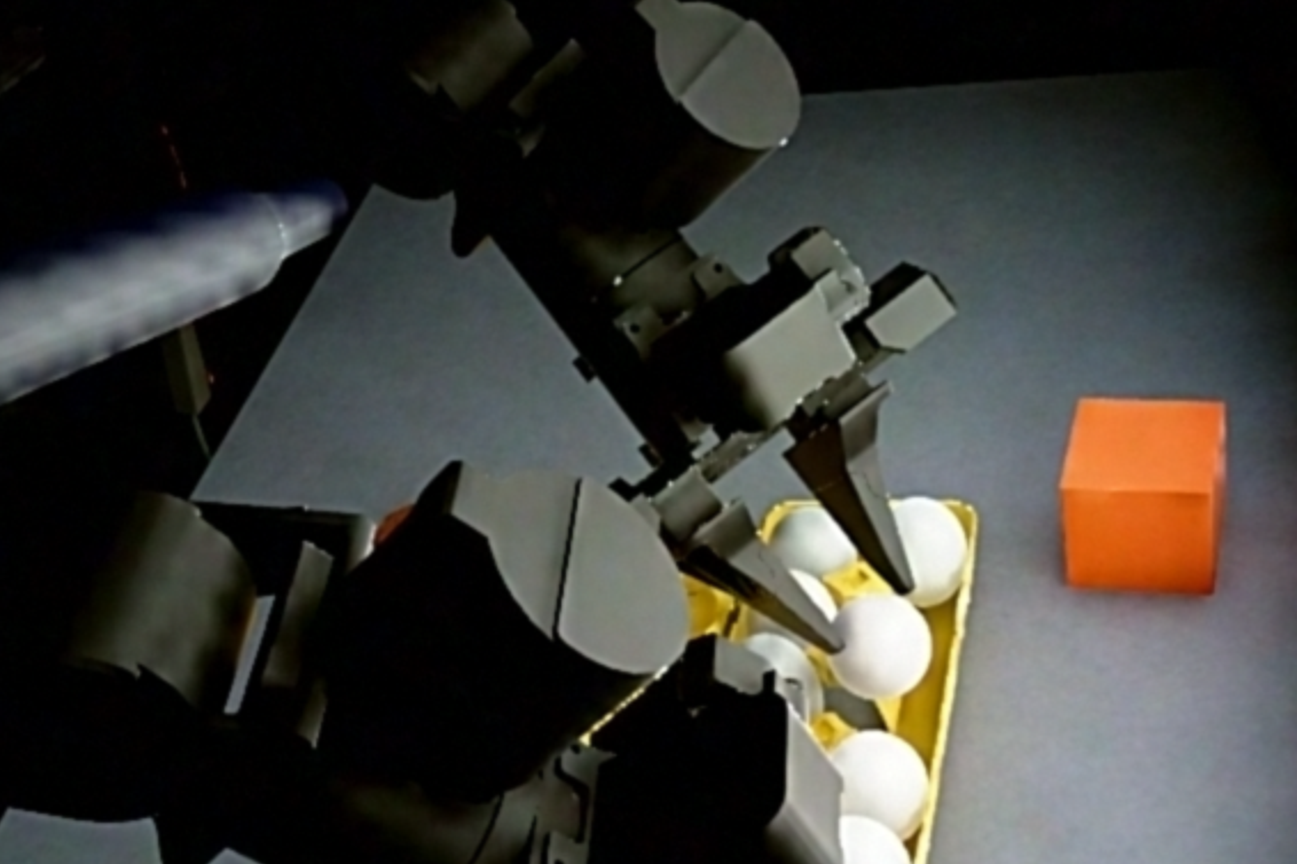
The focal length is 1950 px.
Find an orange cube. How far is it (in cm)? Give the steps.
Location: (1172, 498)
Endpoints: (1141, 590), (1145, 401)
Size in pixels = sqrt((1145 - 1141)**2 + (590 - 401)**2) = 189 px
Real size ~ 8.0 cm
Depth = focal length * real size / size in pixels = 1950 * 8.0 / 189 = 82.5 cm
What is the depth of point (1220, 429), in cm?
80.7
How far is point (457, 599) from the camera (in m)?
0.432
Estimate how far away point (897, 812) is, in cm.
71.1
